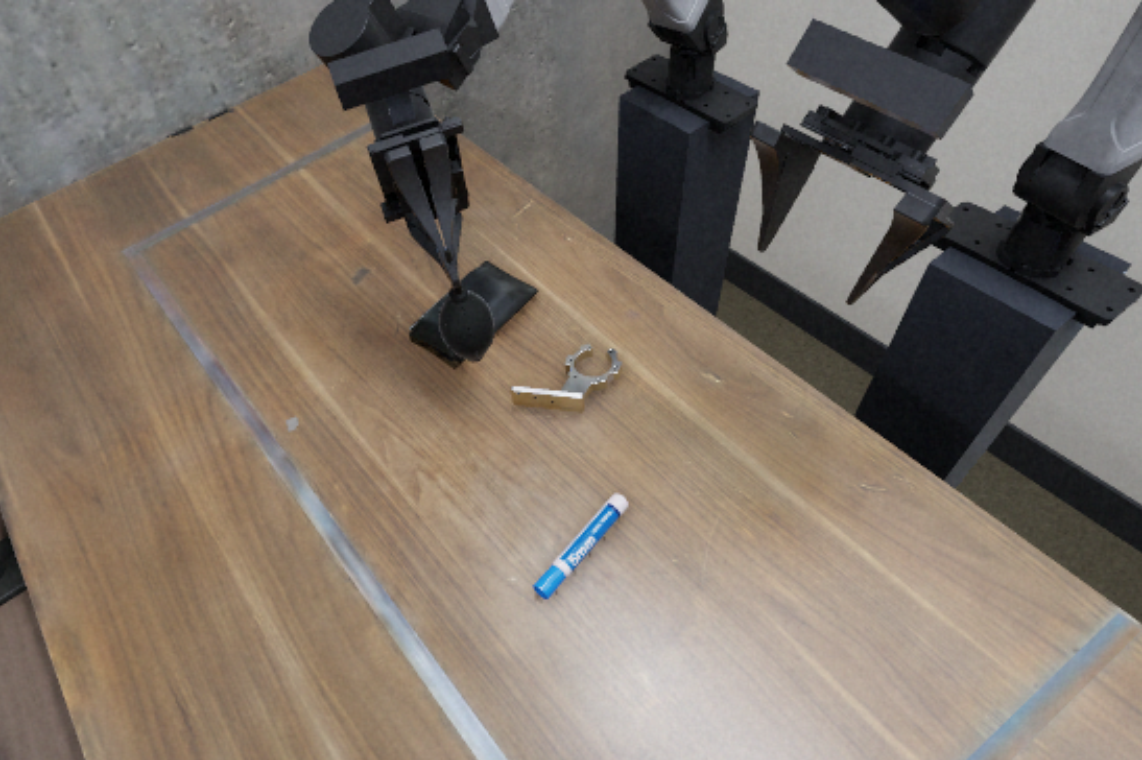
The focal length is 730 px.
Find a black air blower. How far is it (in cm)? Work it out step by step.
Pixel: (477, 333)
Edges: (453, 351), (480, 296)
Apparent size = √((480 − 453)² + (351 − 296)²) = 61 px
Real size ≈ 5.8 cm
Depth = focal length × real size ÷ apparent size = 730 × 5.8 ÷ 61 = 69.4 cm
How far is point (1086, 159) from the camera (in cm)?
65.7
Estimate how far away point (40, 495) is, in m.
0.777
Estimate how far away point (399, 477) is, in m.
0.734
